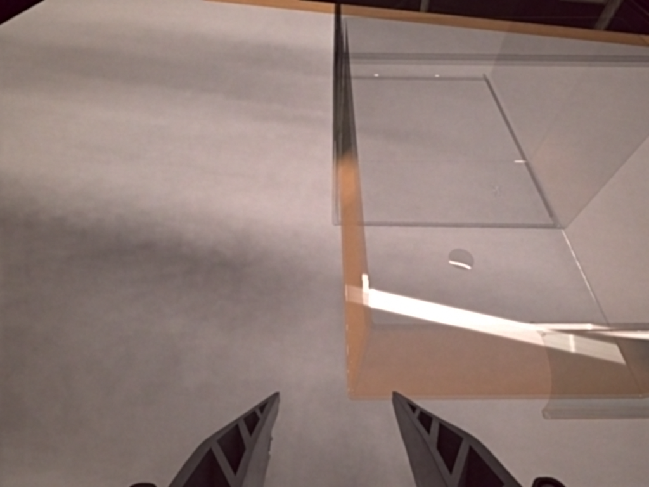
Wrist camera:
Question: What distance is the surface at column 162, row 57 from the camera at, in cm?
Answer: It's roughly 36.8 cm from the lens.

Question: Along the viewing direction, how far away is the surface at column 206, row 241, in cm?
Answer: Roughly 22.7 cm from the viewpoint.

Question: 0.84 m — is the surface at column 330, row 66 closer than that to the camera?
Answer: yes

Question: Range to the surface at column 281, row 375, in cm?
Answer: Its depth is about 17.8 cm.

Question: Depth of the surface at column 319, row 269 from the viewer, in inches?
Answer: About 8.5 in from the camera.

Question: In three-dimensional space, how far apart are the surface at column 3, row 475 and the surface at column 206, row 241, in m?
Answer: Roughly 0.142 m.

